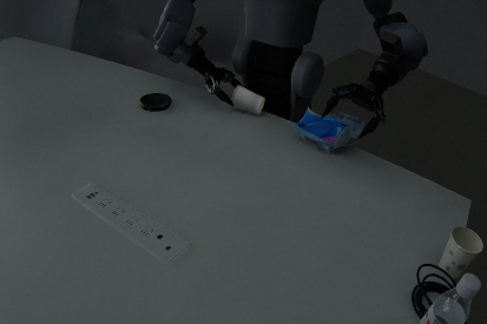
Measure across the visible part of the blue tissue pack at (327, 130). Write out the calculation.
True size: about 14.4 cm
Edge pixels: (300, 120), (350, 139)
Apparent size = sqrt((350 - 300)^2 + (139 - 120)^2) = 53 px
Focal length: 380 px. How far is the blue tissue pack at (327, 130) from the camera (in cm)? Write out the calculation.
Depth = focal length * true size / apparent size = 380 * 14.4 / 53 = 103.2 cm
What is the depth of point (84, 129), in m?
1.04
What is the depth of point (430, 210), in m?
0.80
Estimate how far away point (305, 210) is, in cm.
78.7
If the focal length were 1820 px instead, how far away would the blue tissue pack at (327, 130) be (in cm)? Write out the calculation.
Depth = focal length * true size / apparent size = 1820 * 14.4 / 53 = 494.5 cm
